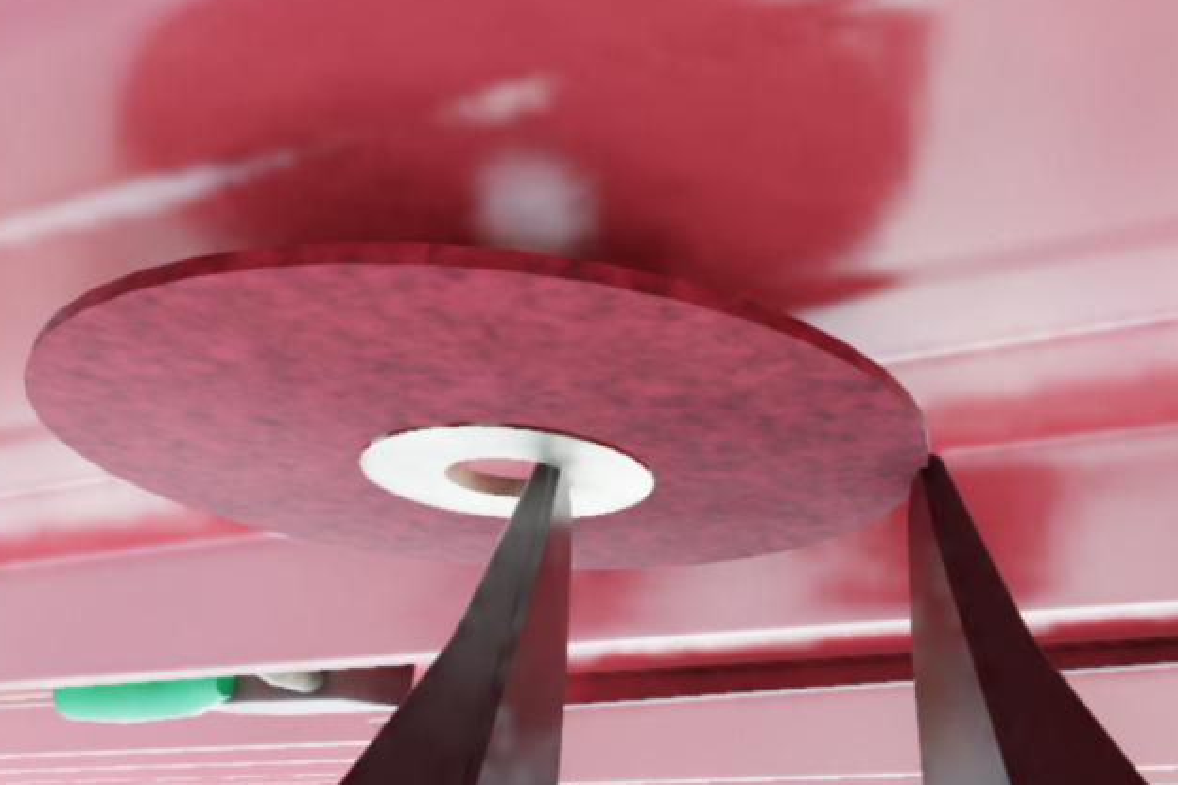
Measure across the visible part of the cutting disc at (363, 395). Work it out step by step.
Real size ~ 9.4 cm
Endpoints: (26, 365), (929, 447)
Size in pixels = sqrt((929 - 26)**2 + (447 - 365)**2) = 907 px
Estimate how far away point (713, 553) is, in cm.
15.9
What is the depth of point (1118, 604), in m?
0.19
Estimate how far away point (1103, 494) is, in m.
0.18
